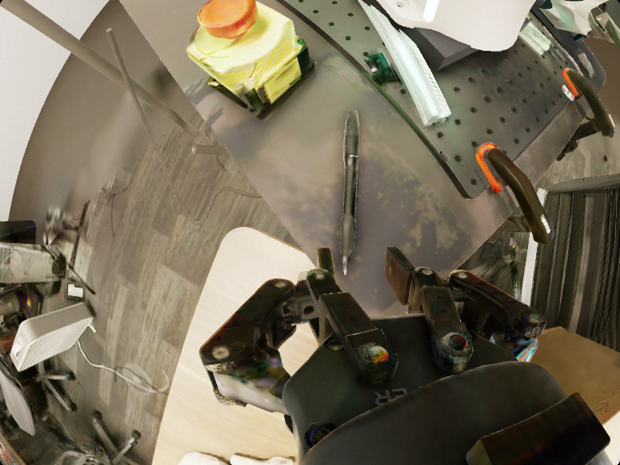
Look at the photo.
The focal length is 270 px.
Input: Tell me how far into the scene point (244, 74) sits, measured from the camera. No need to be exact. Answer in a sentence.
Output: Point (244, 74) is at a depth of 6 in.
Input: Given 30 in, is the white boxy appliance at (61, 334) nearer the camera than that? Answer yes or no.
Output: no
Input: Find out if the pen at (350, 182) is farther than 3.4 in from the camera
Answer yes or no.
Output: yes
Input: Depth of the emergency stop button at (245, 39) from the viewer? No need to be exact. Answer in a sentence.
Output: The camera depth at the emergency stop button at (245, 39) is 6 in.
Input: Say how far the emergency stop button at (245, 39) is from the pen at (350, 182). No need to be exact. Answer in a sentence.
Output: The distance separating the emergency stop button at (245, 39) and the pen at (350, 182) is roughly 6 in.
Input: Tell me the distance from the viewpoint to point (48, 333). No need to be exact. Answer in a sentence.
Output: The camera sees point (48, 333) at a depth of 31 in.
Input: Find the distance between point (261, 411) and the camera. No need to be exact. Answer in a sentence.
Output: The camera is separated from point (261, 411) by 15 in.
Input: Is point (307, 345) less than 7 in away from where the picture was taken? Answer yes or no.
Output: no
